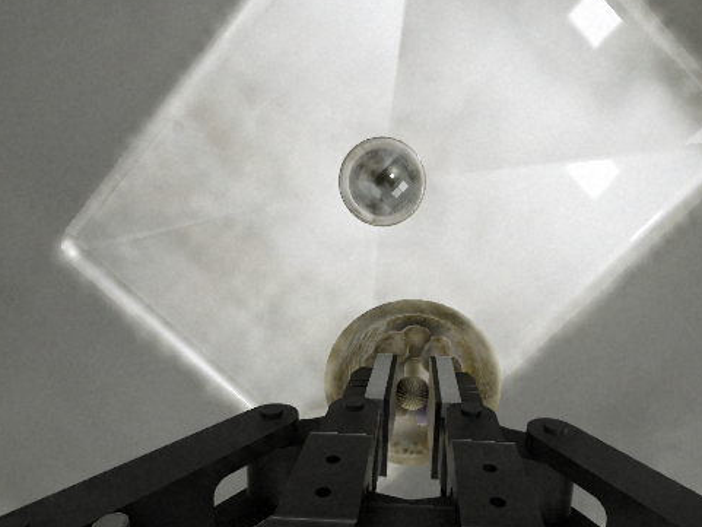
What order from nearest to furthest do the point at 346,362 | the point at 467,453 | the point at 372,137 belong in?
the point at 467,453, the point at 346,362, the point at 372,137

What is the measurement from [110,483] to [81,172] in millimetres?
380

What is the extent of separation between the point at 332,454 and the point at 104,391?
13.26 inches

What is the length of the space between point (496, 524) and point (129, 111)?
1.345ft

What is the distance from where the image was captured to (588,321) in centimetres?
36.0

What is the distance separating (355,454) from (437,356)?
0.232 feet

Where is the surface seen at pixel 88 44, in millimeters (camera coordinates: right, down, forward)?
(-155, -131, 317)

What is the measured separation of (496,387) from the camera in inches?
5.85

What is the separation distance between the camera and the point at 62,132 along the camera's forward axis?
0.357m

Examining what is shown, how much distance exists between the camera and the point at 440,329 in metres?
0.167

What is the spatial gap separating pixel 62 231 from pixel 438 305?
398 millimetres

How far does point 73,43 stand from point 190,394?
269 mm

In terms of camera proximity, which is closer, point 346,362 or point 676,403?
point 346,362

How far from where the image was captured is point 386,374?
0.432ft

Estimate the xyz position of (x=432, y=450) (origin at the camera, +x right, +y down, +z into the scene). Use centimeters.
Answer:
(2.2, 4.9, 11.6)

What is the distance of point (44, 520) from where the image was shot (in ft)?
0.243

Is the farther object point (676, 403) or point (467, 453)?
point (676, 403)

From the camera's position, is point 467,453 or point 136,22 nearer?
point 467,453

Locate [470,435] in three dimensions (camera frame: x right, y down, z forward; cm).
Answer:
(2.7, 3.7, 9.6)

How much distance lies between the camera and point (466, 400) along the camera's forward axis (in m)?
0.123

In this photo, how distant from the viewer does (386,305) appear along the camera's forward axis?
150 millimetres

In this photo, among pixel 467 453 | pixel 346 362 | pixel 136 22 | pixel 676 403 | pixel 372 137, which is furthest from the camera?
pixel 372 137

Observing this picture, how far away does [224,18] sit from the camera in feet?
1.267
